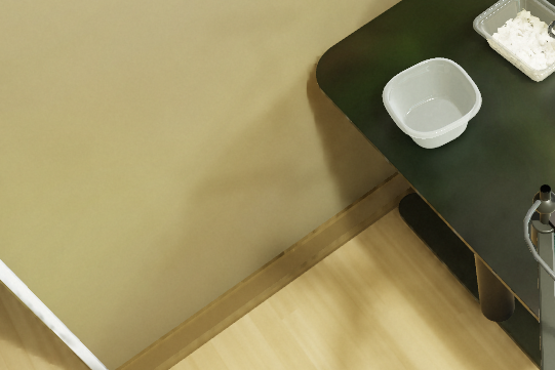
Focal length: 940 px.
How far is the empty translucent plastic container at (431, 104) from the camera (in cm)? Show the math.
True size ≈ 16.3 cm
Opposite edges: (399, 126), (468, 74)
Size in the image = √((468 - 399)² + (126 - 74)²) = 86 px
Depth = focal length · true size / size in the image = 940 · 16.3 / 86 = 178.2 cm
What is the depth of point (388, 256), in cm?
239.7
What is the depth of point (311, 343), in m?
2.29
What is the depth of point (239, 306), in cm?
236.1
